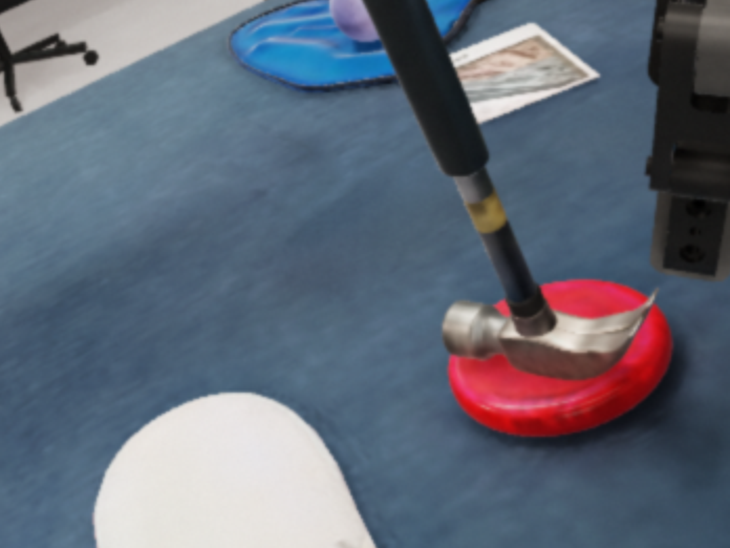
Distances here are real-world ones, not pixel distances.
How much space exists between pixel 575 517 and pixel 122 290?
0.372 m

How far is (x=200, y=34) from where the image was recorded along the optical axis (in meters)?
1.152

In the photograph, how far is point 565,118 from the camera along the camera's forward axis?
27.51 inches

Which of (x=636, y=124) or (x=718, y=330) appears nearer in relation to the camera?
(x=718, y=330)

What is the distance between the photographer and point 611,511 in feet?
1.368

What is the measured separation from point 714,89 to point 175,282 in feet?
1.597

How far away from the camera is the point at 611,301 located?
1.629ft

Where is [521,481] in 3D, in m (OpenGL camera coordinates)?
(0.061, -0.081, -0.444)

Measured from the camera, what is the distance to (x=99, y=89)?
1106 millimetres

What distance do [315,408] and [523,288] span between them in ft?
0.439

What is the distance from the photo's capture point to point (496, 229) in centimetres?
42.6

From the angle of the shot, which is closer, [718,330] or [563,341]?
[563,341]

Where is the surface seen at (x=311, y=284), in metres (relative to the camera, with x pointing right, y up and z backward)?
(-0.030, -0.006, -0.628)

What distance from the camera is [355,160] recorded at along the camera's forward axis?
2.462ft

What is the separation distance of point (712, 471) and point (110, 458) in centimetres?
28.5

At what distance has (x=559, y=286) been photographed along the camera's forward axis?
0.519m

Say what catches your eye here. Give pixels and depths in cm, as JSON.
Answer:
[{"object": "white picture card", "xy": [550, 68], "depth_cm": 76.6}]

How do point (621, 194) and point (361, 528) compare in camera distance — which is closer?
point (361, 528)
